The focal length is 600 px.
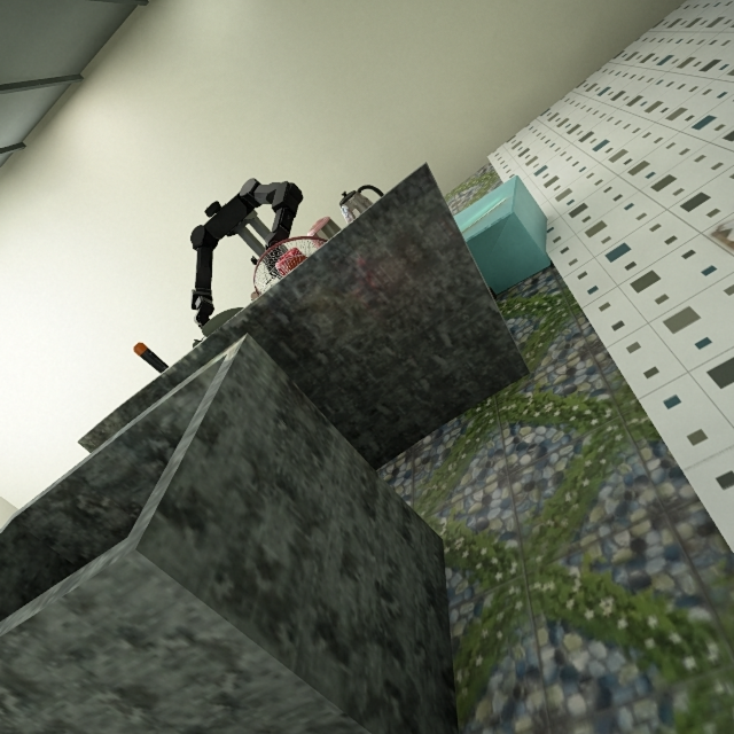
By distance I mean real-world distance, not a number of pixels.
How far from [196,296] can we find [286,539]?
2.03m

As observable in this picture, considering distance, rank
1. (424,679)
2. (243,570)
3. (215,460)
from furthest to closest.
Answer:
(424,679), (215,460), (243,570)

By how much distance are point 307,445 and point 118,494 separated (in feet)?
2.41

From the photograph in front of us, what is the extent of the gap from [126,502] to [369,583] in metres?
0.91

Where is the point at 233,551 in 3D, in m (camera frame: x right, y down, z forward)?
(-0.262, 0.361, 1.168)

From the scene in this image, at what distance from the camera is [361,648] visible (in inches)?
52.45

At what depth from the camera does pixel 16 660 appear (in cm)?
115.0

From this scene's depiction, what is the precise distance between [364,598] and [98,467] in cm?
97.0

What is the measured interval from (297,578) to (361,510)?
42.0cm

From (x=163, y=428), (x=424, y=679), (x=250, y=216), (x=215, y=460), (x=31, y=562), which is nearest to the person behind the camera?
(x=215, y=460)

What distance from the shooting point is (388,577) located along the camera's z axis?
1596mm

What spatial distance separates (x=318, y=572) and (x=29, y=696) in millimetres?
626

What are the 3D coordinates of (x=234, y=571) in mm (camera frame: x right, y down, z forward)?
(-254, 392, 1140)

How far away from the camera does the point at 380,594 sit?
1.52 m

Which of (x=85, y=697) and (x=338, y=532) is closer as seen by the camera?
(x=85, y=697)

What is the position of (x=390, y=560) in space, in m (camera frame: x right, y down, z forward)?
(0.065, 0.538, 1.657)

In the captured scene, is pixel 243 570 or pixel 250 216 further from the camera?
pixel 250 216

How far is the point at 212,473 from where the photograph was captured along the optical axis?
1.24 metres

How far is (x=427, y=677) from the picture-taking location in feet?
4.87

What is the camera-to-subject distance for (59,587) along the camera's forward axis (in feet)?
3.62

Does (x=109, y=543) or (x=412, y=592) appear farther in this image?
(x=109, y=543)

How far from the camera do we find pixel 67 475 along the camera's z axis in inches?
75.38

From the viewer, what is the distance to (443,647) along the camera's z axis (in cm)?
162.7
